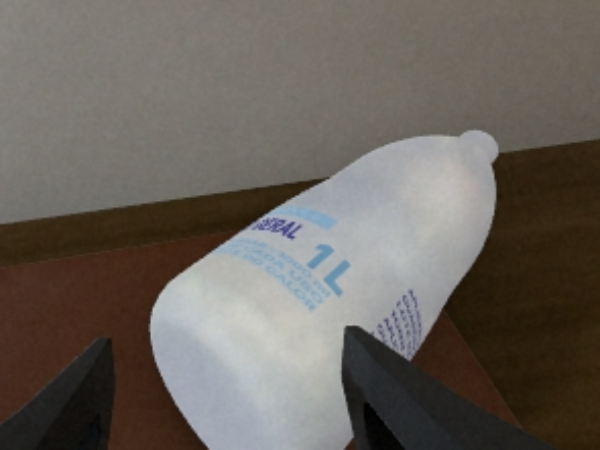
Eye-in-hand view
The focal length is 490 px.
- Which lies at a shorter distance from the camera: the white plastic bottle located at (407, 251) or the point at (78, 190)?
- The white plastic bottle located at (407, 251) is nearer.
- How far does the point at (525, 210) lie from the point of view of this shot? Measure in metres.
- Its depth is about 0.350 metres.
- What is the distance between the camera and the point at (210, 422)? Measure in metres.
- Estimated at 0.199 metres.
